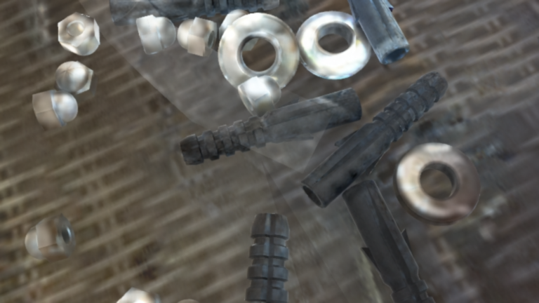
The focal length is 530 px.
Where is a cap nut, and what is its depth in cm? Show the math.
Location: (50, 242)
Edge pixels: (43, 218), (56, 261)
Apparent size = sqrt((56 - 43)^2 + (261 - 218)^2) = 45 px
True size ≈ 1.2 cm
Depth = focal length * true size / apparent size = 530 * 1.2 / 45 = 14.1 cm
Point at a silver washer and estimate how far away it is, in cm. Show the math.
Location: (232, 51)
Edge pixels: (230, 24), (298, 64)
Apparent size = sqrt((298 - 230)^2 + (64 - 24)^2) = 79 px
True size ≈ 2.3 cm
Depth = focal length * true size / apparent size = 530 * 2.3 / 79 = 15.4 cm
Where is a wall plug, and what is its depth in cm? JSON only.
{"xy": [266, 229], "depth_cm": 11.5}
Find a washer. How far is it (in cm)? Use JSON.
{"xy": [323, 22], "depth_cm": 16.9}
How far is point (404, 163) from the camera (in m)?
0.148
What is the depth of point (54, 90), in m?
0.155
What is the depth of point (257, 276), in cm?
11.1
